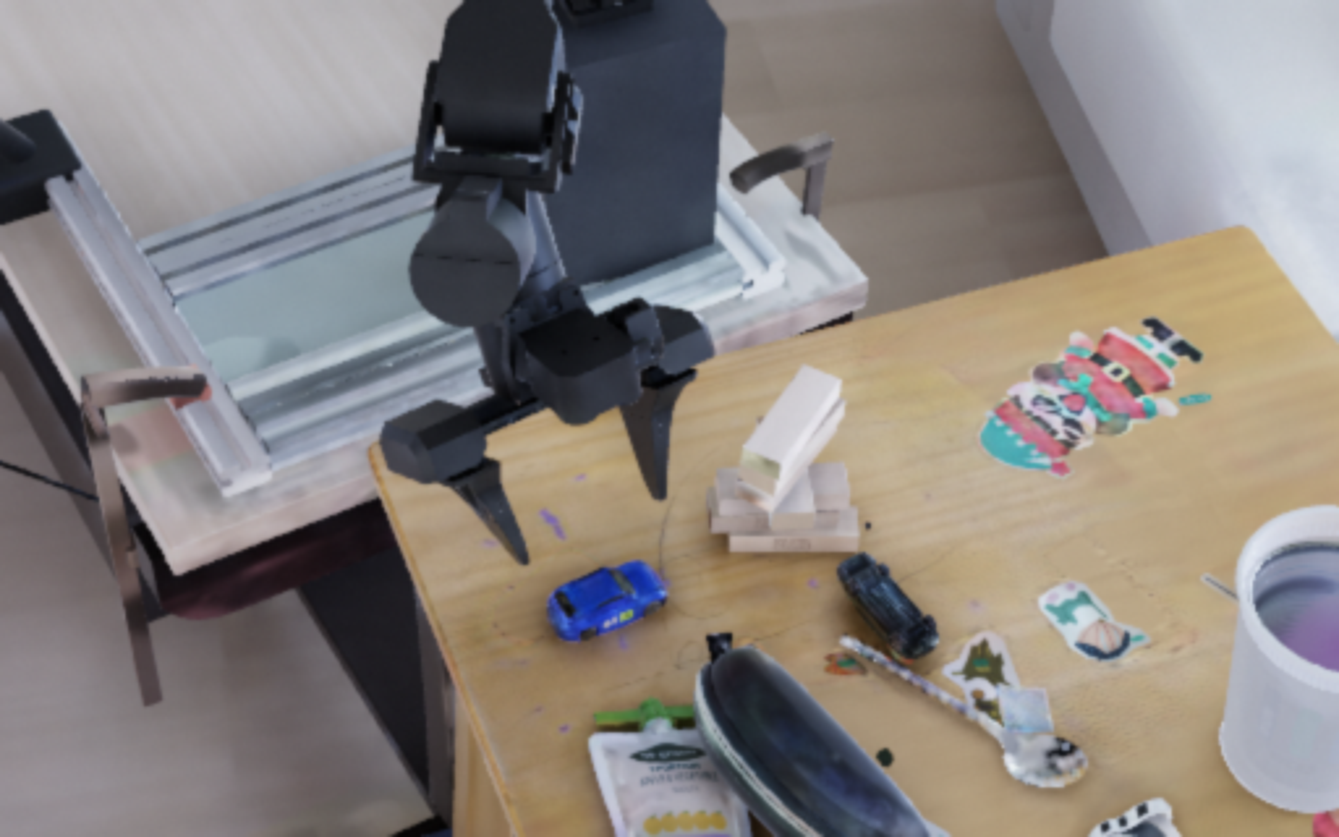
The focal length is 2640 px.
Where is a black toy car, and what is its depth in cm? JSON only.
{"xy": [859, 579], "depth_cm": 150.6}
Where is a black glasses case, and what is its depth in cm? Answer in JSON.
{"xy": [770, 731], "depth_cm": 137.4}
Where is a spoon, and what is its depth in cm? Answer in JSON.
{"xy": [1060, 767], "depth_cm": 143.7}
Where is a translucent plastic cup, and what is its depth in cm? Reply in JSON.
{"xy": [1290, 736], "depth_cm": 137.8}
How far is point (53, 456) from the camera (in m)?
2.661
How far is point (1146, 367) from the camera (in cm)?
165.8
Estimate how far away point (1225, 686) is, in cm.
148.8
